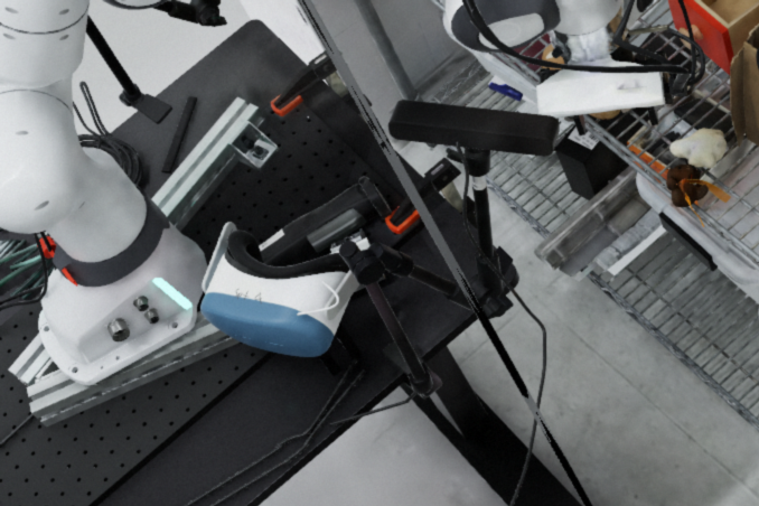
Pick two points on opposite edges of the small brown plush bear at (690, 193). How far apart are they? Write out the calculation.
True span ≈ 4.2 cm
Edge pixels: (679, 207), (702, 180)
Span in the image = √((702 − 679)² + (207 − 180)²) = 35 px
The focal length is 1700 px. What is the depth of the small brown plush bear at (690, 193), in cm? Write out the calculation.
Depth = focal length × true span / span in the image = 1700 × 4.2 / 35 = 204.0 cm
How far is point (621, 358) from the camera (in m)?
2.792
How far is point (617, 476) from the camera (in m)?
2.692
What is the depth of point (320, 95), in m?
2.232
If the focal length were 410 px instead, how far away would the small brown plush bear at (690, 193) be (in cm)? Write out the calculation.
Depth = focal length × true span / span in the image = 410 × 4.2 / 35 = 49.2 cm
